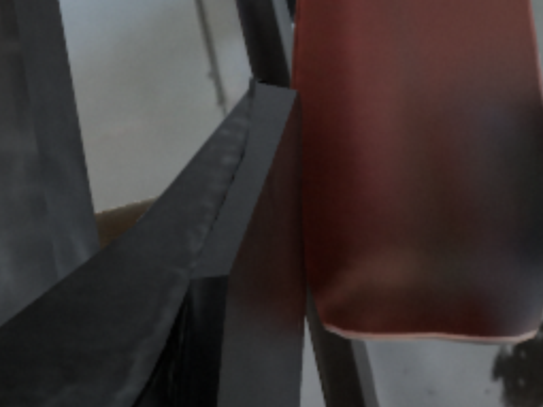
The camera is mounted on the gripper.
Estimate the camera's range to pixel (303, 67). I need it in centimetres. Approximately 15.1 cm.
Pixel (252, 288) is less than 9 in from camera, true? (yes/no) Yes
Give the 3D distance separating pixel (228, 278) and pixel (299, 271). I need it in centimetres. The distance is about 4.6 cm.
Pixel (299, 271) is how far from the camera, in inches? I'd estimate 5.6 in.
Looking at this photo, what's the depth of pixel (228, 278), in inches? Somewhere near 3.8 in.
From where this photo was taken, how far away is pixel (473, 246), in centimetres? About 14.6 cm from the camera.
